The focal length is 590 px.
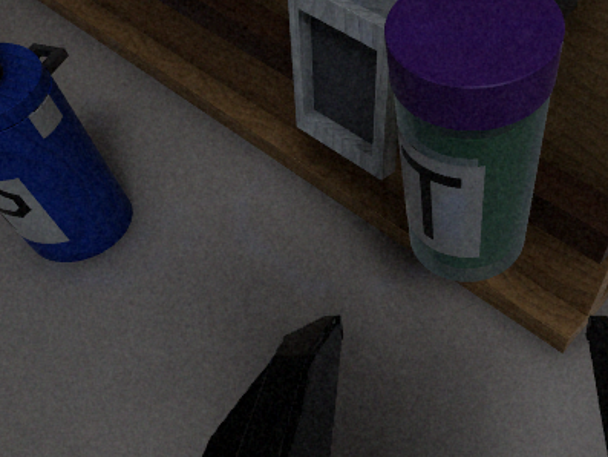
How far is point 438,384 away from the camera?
22.5 centimetres

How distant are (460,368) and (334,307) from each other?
61 mm

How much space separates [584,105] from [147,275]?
200 millimetres

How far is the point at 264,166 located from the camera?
12.61 inches

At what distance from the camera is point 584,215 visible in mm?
173

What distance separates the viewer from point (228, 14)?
26.7cm

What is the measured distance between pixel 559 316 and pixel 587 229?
6.2cm

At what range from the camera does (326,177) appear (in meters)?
0.29

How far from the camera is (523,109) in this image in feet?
0.41

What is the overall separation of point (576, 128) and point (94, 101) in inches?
11.03

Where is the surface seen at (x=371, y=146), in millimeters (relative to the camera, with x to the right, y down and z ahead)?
(28, -29, 228)

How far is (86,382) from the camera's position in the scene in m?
0.26

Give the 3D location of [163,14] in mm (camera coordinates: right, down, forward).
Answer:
(-66, -106, 349)

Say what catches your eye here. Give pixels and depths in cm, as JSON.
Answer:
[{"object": "blue container", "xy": [48, 160], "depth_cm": 26.1}, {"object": "purple-lidded green jar", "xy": [495, 63], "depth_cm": 12.3}]

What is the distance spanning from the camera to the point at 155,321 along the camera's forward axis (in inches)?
10.61
